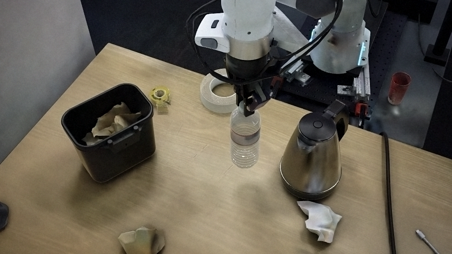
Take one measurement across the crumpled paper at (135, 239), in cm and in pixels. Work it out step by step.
Physical size ~ 9.8 cm
Edges: (118, 239), (164, 239)
Apparent size = 164 - 118 = 46 px
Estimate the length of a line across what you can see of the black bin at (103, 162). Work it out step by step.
Physical size ~ 19.2 cm
Edges: (76, 151), (153, 109)
Apparent size = sqrt((153 - 76)**2 + (151 - 109)**2) = 88 px
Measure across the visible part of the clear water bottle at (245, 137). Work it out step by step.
Physical size ~ 6.2 cm
Edges: (230, 137), (259, 137)
Apparent size = 259 - 230 = 29 px
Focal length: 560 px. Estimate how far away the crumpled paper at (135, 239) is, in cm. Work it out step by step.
Distance from the camera = focal length * physical size / apparent size = 560 * 9.8 / 46 = 119.3 cm
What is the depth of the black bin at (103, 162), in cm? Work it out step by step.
Distance from the camera = focal length * physical size / apparent size = 560 * 19.2 / 88 = 122.2 cm
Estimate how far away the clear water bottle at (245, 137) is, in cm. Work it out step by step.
Distance from the camera = focal length * physical size / apparent size = 560 * 6.2 / 29 = 119.7 cm
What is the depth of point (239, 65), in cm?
96.6
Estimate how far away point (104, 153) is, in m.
1.220
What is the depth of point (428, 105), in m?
1.574
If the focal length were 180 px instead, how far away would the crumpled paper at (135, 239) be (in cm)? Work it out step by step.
Distance from the camera = focal length * physical size / apparent size = 180 * 9.8 / 46 = 38.3 cm
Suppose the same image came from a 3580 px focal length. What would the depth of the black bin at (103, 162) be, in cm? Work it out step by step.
Distance from the camera = focal length * physical size / apparent size = 3580 * 19.2 / 88 = 781.1 cm
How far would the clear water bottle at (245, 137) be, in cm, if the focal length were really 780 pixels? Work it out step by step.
Distance from the camera = focal length * physical size / apparent size = 780 * 6.2 / 29 = 166.8 cm
